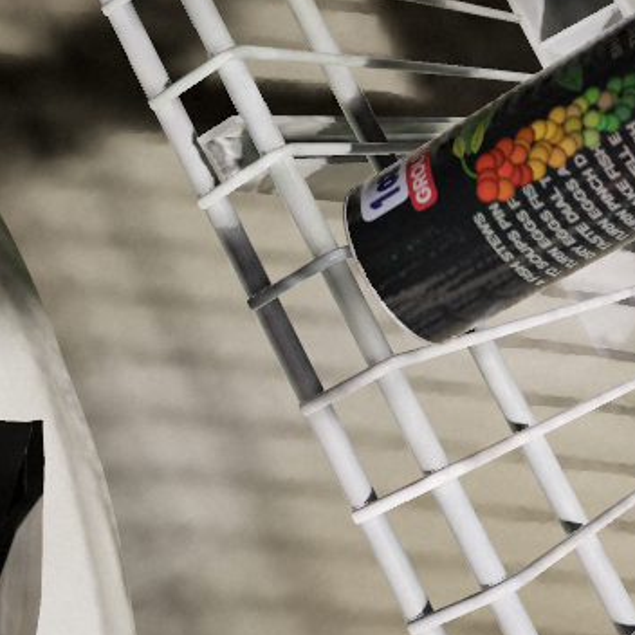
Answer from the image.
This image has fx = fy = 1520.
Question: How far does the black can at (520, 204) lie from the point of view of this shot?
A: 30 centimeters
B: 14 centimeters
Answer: A: 30 centimeters

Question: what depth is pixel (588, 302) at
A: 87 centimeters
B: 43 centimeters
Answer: B: 43 centimeters

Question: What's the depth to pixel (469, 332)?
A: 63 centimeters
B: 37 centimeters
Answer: B: 37 centimeters

